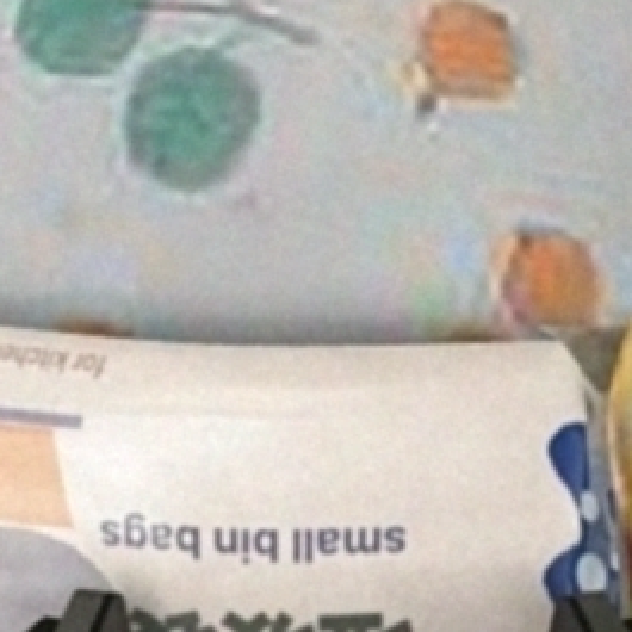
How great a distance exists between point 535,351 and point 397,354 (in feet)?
0.080

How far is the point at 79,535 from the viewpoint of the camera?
0.115 meters

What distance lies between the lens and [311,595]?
114mm

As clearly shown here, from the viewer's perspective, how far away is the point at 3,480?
4.56 inches

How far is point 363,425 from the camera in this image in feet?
0.378

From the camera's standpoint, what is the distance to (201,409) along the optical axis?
11.7cm

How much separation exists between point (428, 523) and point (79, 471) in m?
0.057

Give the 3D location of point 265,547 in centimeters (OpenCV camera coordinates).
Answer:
(-0.8, 3.7, 11.4)

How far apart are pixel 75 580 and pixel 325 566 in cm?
4.2

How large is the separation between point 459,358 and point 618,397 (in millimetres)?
39

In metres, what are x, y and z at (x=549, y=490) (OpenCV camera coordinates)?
(0.038, 0.029, 0.113)

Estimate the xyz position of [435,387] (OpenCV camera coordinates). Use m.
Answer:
(0.019, 0.012, 0.118)

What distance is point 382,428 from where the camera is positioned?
0.377 ft

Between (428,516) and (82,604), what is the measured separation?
5.5 centimetres

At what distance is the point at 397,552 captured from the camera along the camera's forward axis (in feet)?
0.370

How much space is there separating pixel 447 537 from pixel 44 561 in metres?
0.068

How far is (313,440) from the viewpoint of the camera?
0.115 meters

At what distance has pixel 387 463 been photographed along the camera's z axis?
11.4 centimetres
